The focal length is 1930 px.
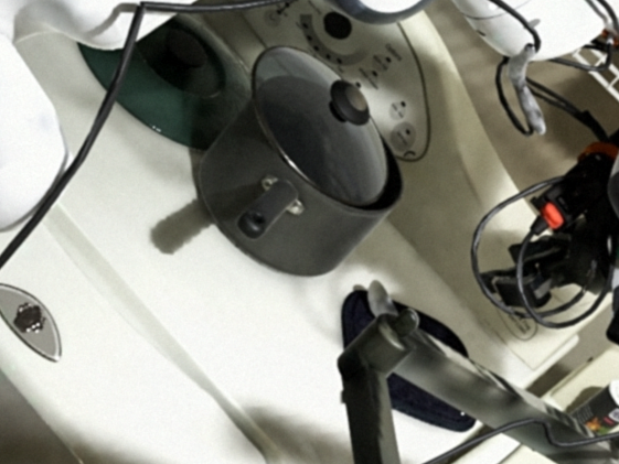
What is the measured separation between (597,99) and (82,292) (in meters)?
0.857

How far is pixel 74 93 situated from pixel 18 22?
1.784 feet

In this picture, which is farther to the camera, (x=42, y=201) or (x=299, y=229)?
(x=299, y=229)

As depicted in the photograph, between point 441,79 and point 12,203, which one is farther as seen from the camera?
point 441,79

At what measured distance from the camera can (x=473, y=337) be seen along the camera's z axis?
2.136m

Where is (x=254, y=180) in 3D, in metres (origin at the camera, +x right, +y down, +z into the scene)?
(-0.055, -0.052, 1.933)

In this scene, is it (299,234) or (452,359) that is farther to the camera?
(299,234)

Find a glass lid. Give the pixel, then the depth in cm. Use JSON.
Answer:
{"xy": [344, 130], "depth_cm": 196.5}

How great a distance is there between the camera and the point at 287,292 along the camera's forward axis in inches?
77.86

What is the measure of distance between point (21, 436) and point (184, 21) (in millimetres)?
579

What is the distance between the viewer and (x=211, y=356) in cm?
184.3

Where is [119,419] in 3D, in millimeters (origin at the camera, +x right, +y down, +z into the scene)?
(-175, 173, 1783)

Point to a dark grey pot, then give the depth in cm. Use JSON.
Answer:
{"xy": [257, 175], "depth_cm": 193.0}

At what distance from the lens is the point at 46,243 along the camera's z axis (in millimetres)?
1833

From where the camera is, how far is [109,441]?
1772 millimetres

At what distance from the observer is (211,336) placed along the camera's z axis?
1856 millimetres

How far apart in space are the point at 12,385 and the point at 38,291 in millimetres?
92

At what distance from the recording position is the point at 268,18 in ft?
7.295

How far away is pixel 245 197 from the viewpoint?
6.376ft
